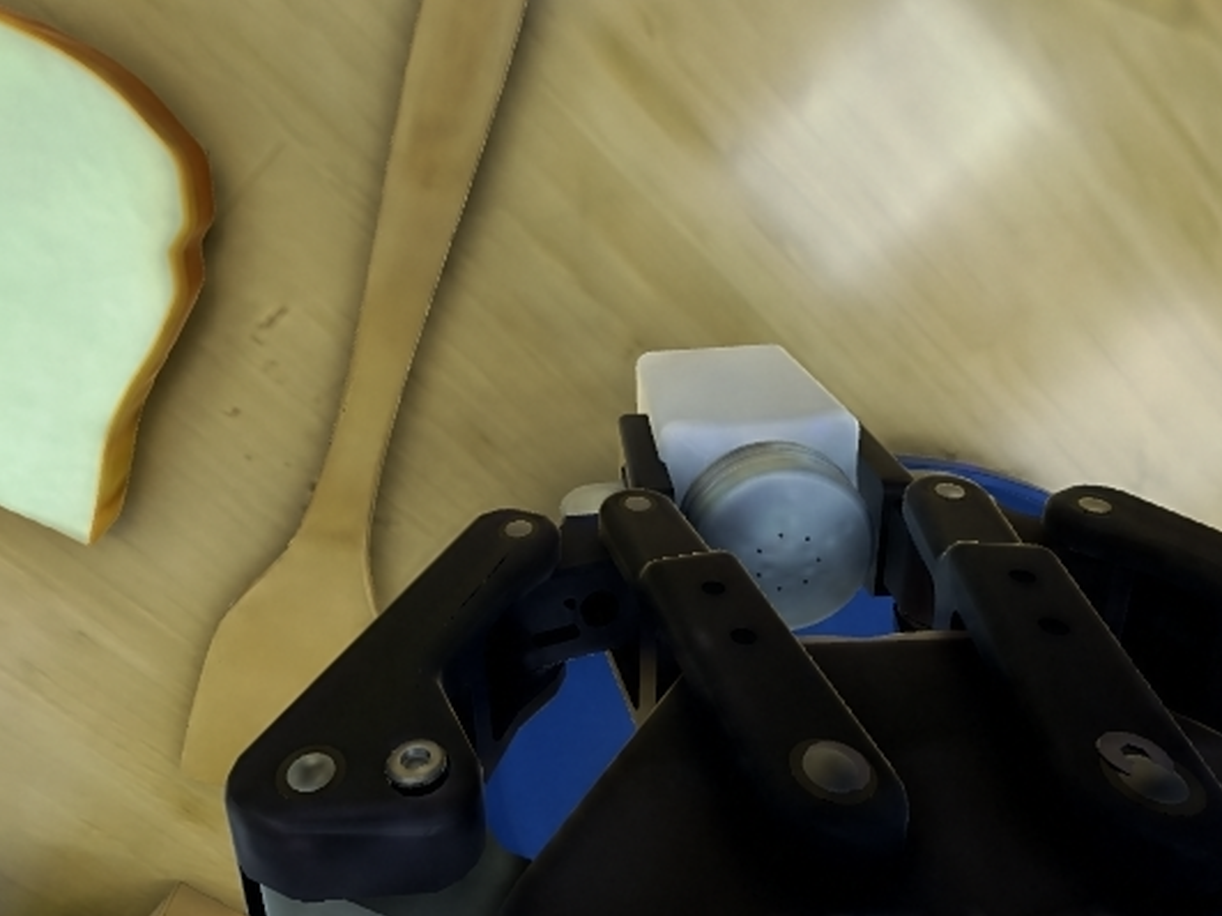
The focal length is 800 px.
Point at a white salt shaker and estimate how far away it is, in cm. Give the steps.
Pixel: (691, 424)
Edge pixels: (651, 431), (846, 408)
Apparent size = sqrt((846 - 651)^2 + (431 - 408)^2) = 196 px
True size: about 3.5 cm
Distance = focal length * true size / apparent size = 800 * 3.5 / 196 = 14.3 cm
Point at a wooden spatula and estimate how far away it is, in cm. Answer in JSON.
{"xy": [288, 636], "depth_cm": 26.2}
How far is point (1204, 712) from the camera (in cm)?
10.2
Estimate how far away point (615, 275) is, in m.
0.228
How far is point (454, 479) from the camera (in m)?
0.250
